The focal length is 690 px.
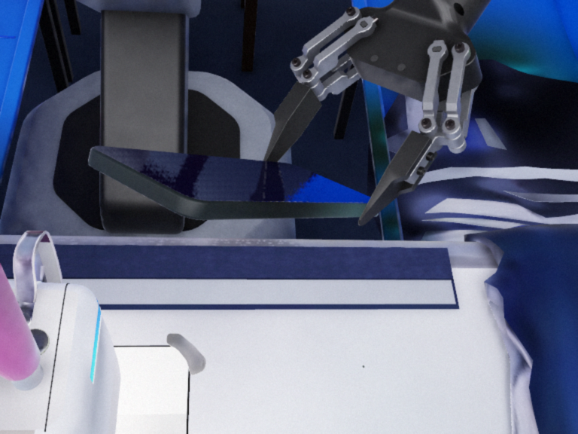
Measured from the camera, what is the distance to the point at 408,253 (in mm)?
638

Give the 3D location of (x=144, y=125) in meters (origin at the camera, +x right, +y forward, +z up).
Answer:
(-0.222, 1.057, 0.141)

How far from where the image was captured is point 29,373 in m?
0.300

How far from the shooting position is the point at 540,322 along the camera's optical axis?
1.900 ft

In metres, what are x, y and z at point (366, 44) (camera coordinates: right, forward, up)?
(0.047, 0.419, 0.105)

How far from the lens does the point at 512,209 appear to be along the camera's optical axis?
920 millimetres

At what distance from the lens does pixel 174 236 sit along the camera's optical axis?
1.114 m

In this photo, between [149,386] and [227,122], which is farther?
[227,122]

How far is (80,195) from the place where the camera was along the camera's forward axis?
44.67 inches

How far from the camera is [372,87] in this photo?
3.340 feet

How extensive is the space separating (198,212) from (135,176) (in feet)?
0.115

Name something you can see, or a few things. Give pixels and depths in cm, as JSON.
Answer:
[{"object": "dark rectangular slab", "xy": [260, 186], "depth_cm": 33.9}]

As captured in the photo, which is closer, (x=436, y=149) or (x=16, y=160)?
(x=436, y=149)

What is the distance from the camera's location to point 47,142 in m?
1.194

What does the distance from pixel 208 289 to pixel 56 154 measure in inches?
27.26

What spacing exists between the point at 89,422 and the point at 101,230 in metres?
0.799

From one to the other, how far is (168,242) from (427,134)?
31.8cm

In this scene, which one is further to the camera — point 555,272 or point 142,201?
point 142,201
